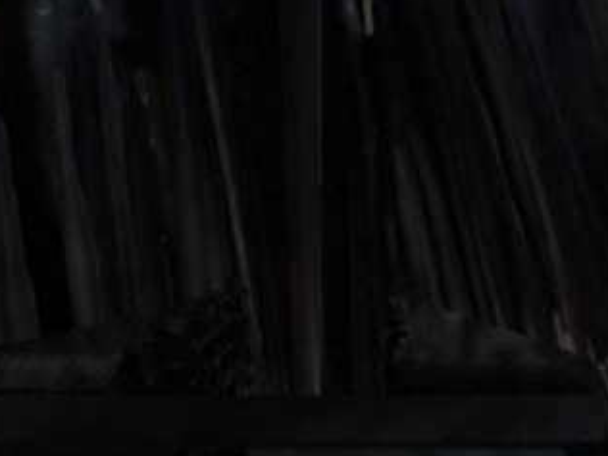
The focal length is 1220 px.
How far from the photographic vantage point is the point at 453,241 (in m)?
0.236

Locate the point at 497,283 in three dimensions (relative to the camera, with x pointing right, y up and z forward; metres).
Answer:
(0.037, -0.011, 0.234)

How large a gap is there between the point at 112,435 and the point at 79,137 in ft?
0.424

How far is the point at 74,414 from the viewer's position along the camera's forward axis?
120mm

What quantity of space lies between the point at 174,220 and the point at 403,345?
0.367 feet

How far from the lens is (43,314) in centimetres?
24.5

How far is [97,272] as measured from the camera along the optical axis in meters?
0.236

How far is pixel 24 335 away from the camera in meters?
0.237

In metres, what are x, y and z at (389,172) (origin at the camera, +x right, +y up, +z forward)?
(0.017, 0.011, 0.237)

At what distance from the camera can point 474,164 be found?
0.747 ft

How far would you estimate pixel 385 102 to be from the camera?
0.753 feet

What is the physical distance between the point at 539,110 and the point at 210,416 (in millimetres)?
127

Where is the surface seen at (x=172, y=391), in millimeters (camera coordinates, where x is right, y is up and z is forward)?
(-15, -19, 144)

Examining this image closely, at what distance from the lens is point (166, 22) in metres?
0.229

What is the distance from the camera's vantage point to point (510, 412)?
117 millimetres

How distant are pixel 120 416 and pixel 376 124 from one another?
0.412 ft

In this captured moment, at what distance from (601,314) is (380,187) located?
50 mm
